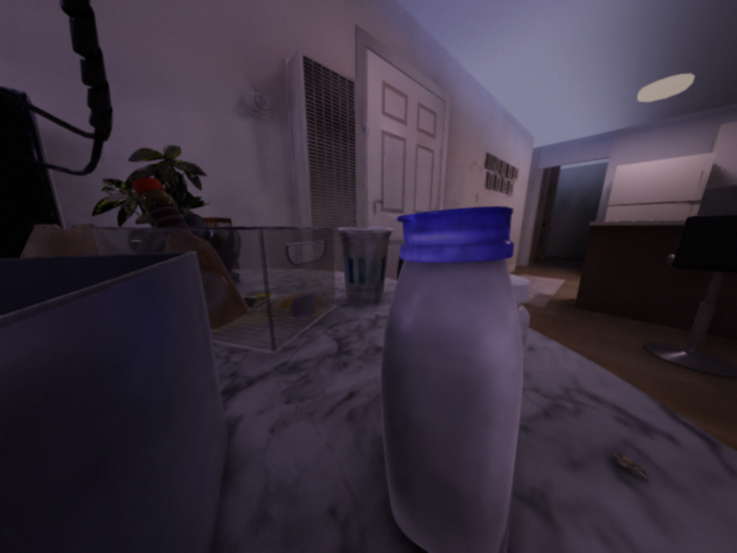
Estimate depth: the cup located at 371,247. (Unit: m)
0.349 meters
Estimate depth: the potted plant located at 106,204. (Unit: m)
0.624 meters
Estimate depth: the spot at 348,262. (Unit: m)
0.366 meters
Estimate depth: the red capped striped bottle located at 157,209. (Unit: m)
0.236 meters
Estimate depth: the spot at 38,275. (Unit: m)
0.088 meters
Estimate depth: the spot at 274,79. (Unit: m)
1.149 meters
